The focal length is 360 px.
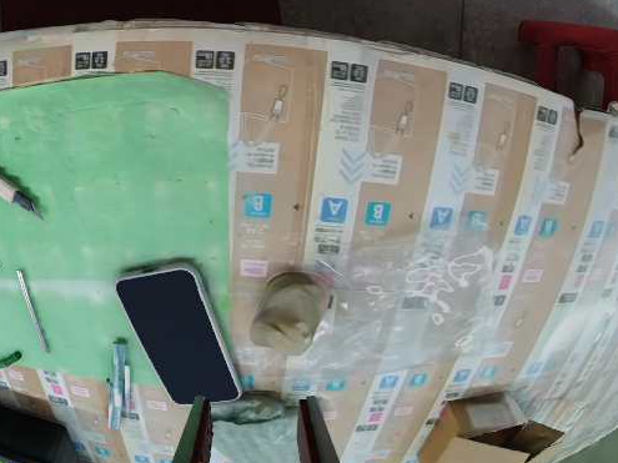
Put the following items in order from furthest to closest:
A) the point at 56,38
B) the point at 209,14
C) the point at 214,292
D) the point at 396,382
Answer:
1. the point at 209,14
2. the point at 396,382
3. the point at 214,292
4. the point at 56,38

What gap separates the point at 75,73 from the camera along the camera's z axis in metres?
0.211

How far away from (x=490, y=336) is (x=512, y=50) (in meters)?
0.997

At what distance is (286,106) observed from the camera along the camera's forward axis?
9.71 inches

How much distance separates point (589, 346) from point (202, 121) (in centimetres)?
60.7

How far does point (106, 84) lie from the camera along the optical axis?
0.218 meters

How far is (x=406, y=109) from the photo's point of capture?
259mm

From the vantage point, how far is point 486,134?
0.904 ft

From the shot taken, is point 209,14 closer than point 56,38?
No

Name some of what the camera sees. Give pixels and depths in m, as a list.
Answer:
- green mat [159, 165]: 0.249 m
- black smartphone [164, 313]: 0.289 m
- brown cardboard box [475, 452]: 0.352 m
- clear plastic bag [390, 327]: 0.334 m

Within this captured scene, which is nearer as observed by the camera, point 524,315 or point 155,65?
point 155,65

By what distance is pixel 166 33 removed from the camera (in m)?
0.214

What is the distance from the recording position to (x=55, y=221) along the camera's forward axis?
9.96 inches

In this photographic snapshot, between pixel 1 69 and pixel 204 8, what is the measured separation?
0.436m

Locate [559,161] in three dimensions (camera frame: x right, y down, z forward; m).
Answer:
(0.251, -0.063, 0.296)

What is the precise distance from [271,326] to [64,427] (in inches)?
13.93

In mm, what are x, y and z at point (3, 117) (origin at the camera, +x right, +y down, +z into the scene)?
(-248, -92, 210)

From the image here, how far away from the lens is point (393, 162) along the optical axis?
274 millimetres
